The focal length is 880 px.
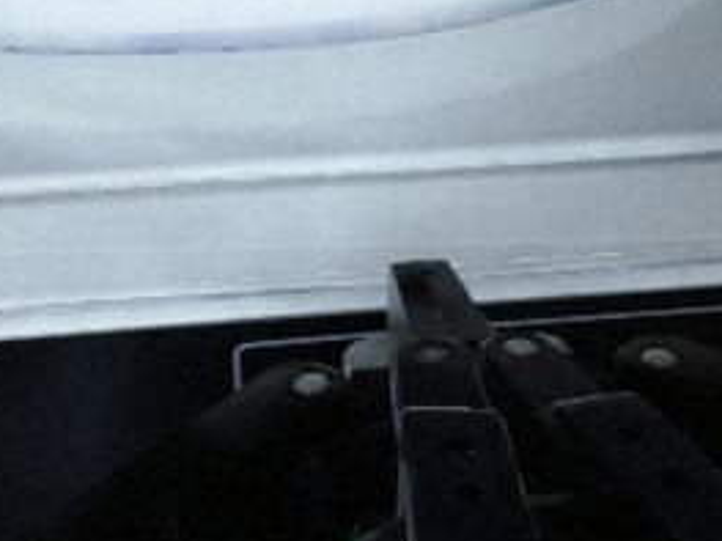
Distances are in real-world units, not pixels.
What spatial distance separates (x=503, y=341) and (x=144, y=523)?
61 millimetres

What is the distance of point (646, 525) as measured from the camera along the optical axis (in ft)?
0.286

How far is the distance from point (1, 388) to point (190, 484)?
0.103 metres

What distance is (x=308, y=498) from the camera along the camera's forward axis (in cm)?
12.3

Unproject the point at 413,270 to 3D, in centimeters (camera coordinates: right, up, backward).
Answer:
(0.9, 0.0, -16.3)

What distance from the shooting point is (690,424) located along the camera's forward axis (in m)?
0.124

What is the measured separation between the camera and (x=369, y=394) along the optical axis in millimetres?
128

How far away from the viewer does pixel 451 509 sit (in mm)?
88

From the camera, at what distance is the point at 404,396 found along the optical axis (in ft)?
0.379

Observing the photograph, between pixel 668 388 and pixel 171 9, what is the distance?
0.206 meters

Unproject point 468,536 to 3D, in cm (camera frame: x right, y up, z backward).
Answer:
(1.0, -2.5, -8.4)

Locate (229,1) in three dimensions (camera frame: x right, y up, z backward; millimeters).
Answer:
(-41, 83, -273)

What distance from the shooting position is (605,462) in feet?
0.314

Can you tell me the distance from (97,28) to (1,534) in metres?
0.170

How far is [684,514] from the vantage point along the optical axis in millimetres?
87

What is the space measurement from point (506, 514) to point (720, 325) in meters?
0.135

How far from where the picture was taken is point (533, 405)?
0.374 feet
